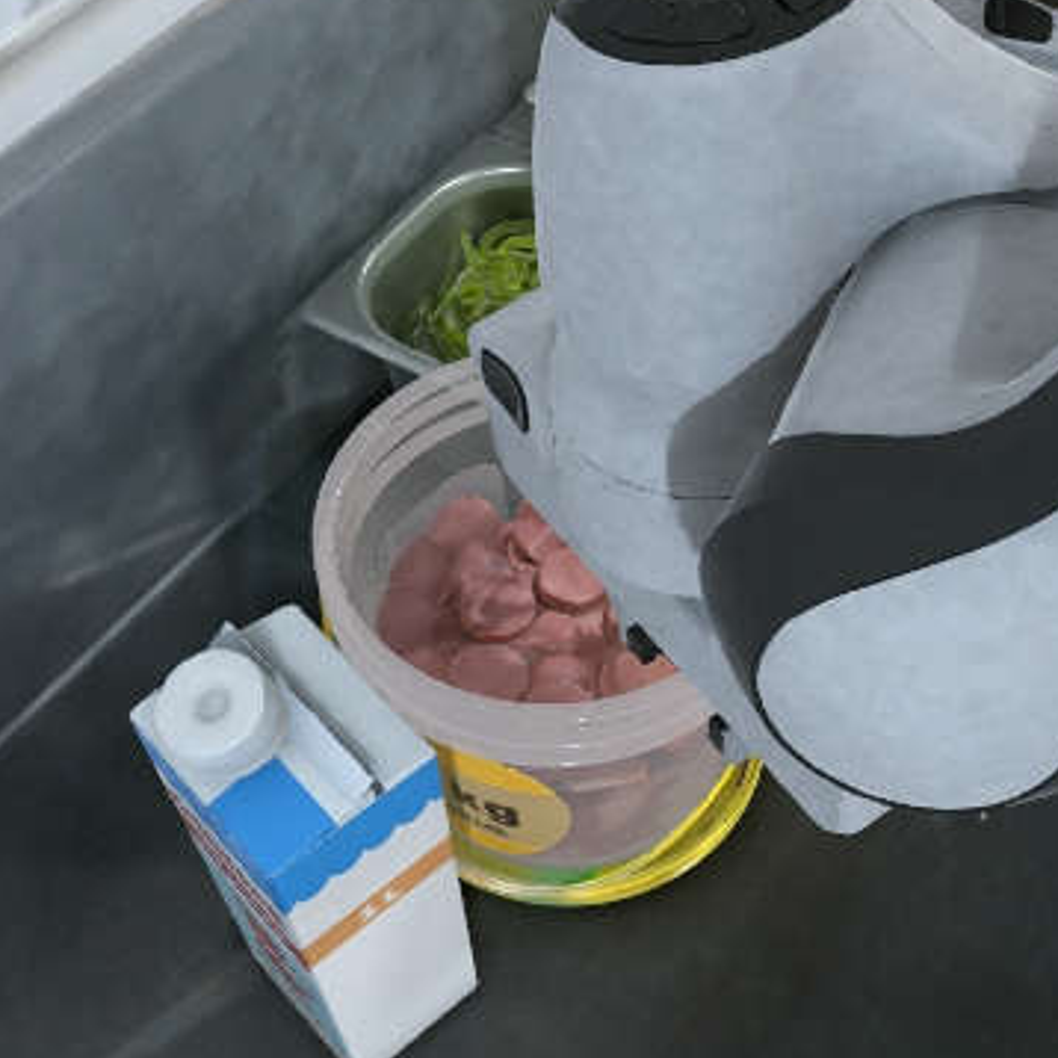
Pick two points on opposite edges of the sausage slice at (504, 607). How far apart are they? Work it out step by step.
Real size: about 3.3 cm
Edge pixels: (461, 607), (534, 607)
Apparent size = 534 - 461 = 73 px
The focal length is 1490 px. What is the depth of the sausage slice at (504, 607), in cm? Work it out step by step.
Depth = focal length * real size / apparent size = 1490 * 3.3 / 73 = 67.4 cm
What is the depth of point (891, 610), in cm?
28.0
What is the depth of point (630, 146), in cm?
32.1
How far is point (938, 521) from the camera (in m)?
0.27
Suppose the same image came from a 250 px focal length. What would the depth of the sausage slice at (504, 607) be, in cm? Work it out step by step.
Depth = focal length * real size / apparent size = 250 * 3.3 / 73 = 11.3 cm
